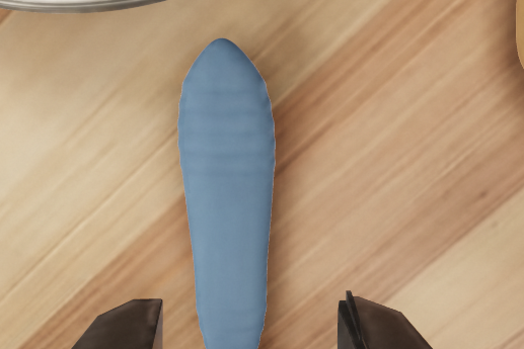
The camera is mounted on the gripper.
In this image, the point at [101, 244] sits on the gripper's left.
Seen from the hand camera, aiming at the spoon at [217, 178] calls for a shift up.
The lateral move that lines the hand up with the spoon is 0.3 inches to the left.
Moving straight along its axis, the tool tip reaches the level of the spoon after 1.0 inches.
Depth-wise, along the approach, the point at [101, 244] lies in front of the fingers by 1.5 inches.
